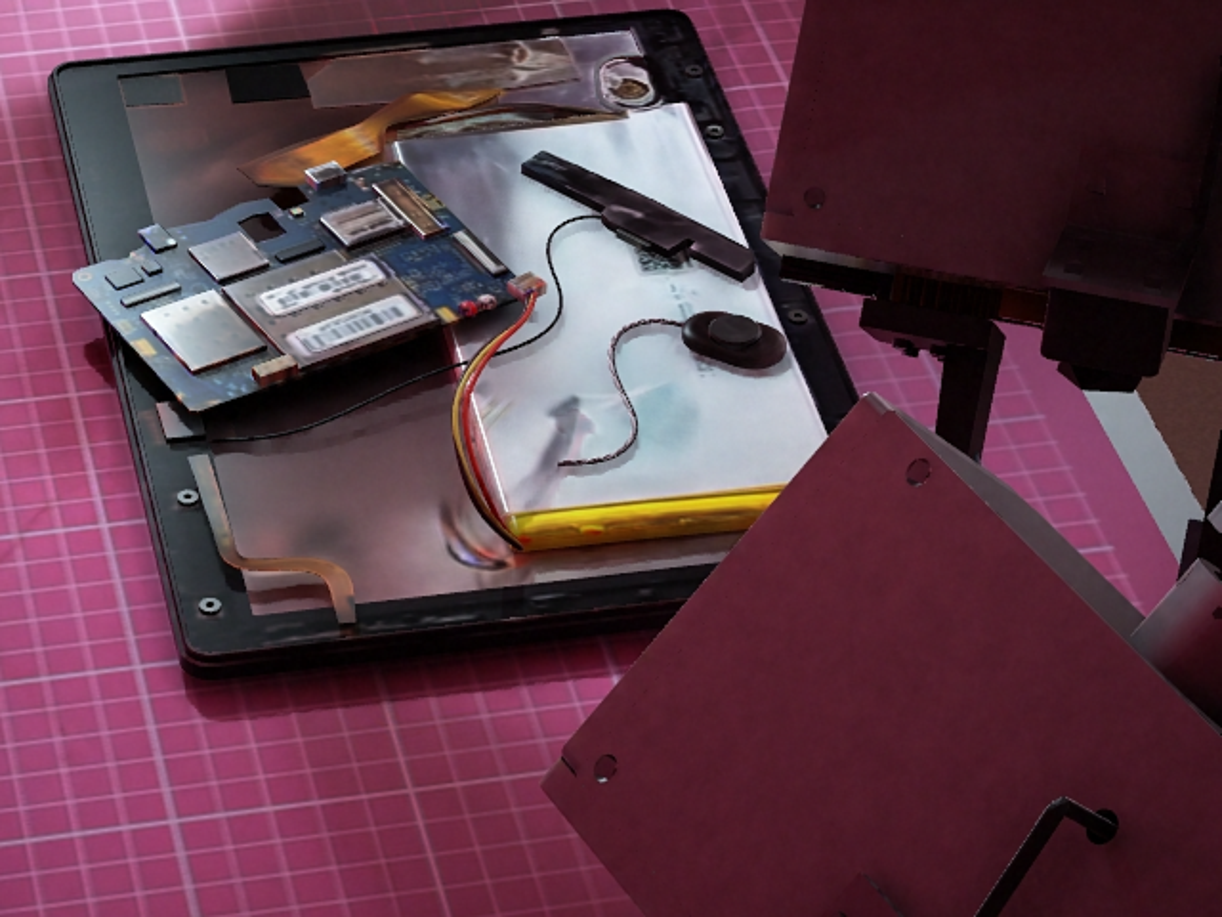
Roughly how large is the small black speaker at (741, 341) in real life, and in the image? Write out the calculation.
Physical size ≈ 2.6 cm
Edge pixels: (684, 322), (784, 356)
Size in the image = √((784 - 684)² + (356 - 322)²) = 106 px
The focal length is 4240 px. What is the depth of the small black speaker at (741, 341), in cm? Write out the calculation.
Distance = focal length × physical size / size in the image = 4240 × 2.6 / 106 = 104.0 cm
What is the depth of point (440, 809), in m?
0.891
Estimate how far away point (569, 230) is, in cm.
104.4
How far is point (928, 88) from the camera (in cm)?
87.6
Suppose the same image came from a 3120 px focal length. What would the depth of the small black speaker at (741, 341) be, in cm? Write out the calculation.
Distance = focal length × physical size / size in the image = 3120 × 2.6 / 106 = 76.5 cm
